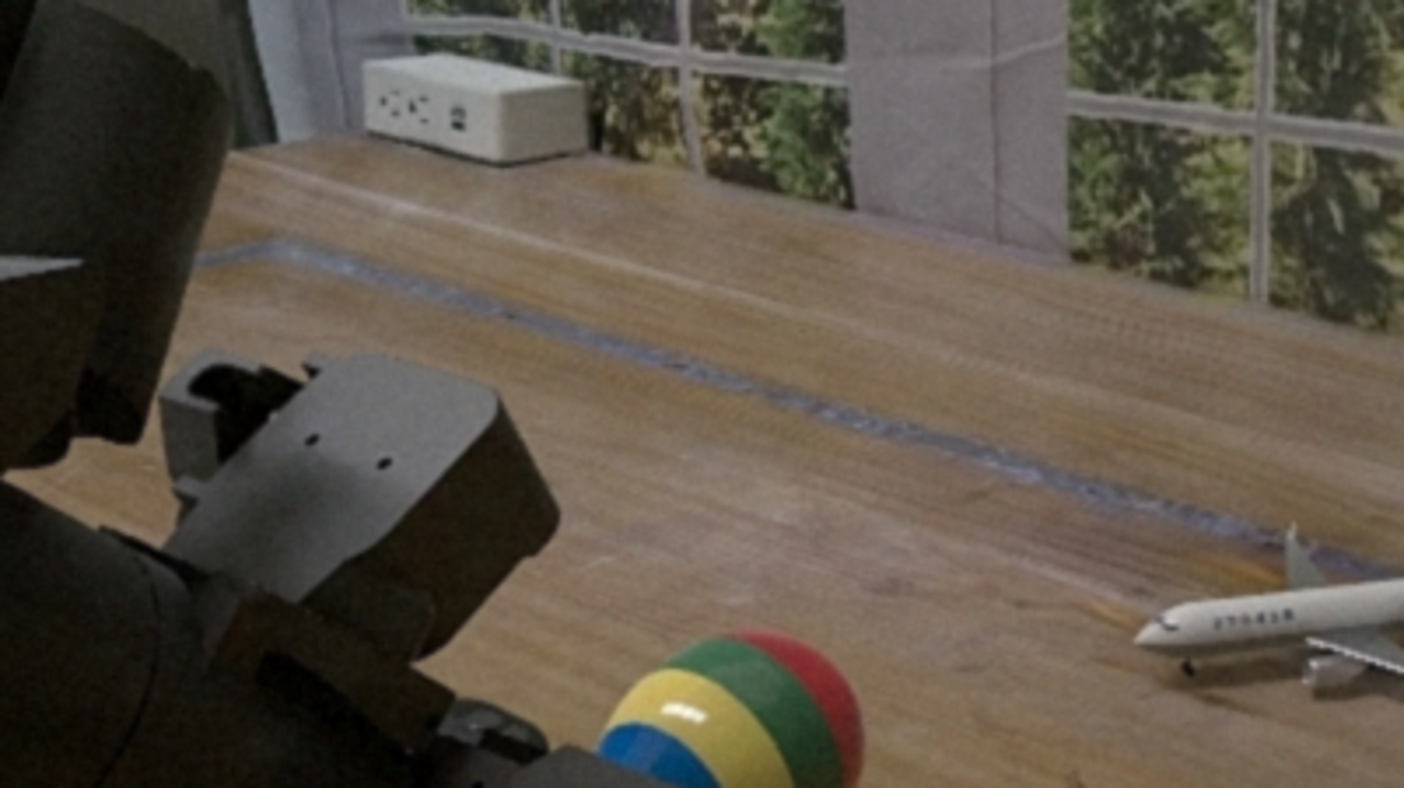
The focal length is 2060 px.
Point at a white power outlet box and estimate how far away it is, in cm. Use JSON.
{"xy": [407, 103], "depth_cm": 130.5}
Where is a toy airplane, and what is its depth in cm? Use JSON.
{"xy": [1321, 607], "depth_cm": 64.2}
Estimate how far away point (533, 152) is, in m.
1.278
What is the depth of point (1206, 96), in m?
1.023
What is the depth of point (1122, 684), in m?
0.635
